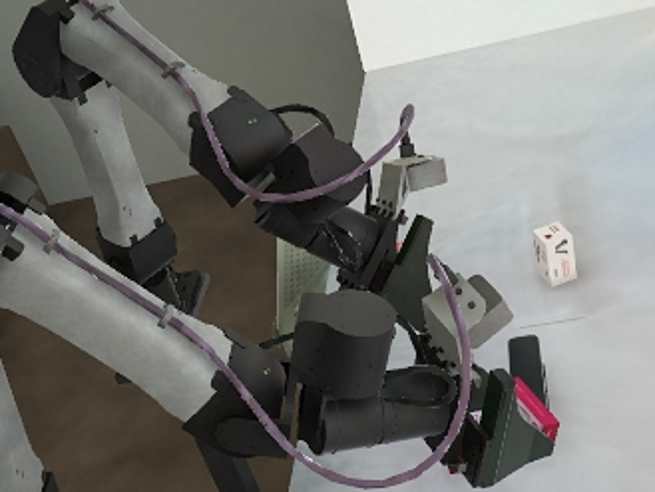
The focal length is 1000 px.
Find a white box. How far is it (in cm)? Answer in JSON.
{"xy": [556, 259], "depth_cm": 112.3}
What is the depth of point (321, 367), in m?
0.720
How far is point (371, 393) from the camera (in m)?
0.730
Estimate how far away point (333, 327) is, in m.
0.693
